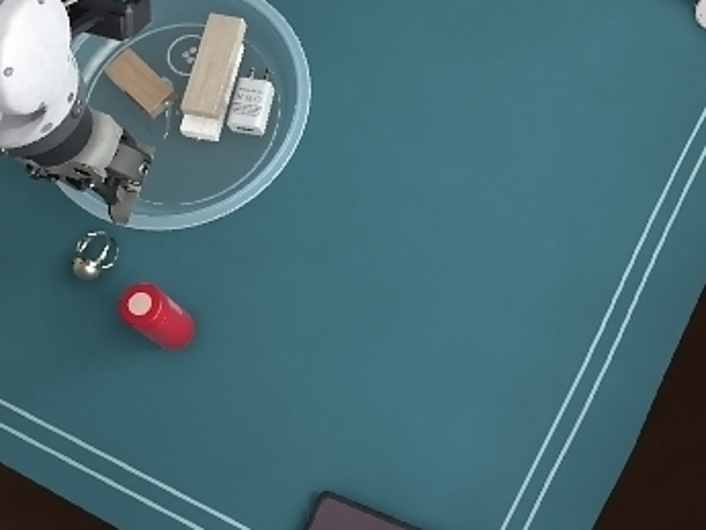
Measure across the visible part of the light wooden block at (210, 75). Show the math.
Physical span ≈ 9.2 cm
Endpoints: (198, 116), (228, 16)
Span in the image = √((228 - 198)² + (116 - 16)²) = 104 px
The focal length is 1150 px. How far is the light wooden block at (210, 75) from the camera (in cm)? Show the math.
Depth = focal length × physical span / span in the image = 1150 × 9.2 / 104 = 101.7 cm
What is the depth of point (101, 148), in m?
0.760
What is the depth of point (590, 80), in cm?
100.3
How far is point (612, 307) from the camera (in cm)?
94.0
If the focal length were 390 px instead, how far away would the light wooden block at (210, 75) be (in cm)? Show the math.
Depth = focal length × physical span / span in the image = 390 × 9.2 / 104 = 34.5 cm
